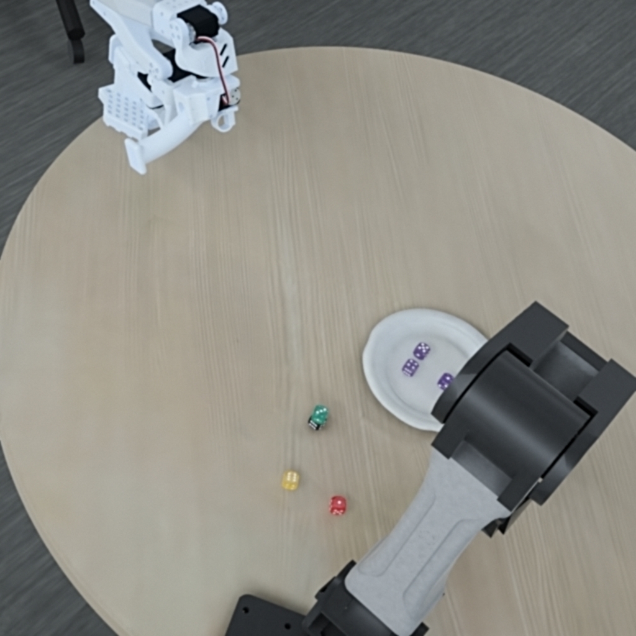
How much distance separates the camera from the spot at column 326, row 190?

1.28 m

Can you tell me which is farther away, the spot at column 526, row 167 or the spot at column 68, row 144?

the spot at column 68, row 144

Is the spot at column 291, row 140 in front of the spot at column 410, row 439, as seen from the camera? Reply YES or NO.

NO

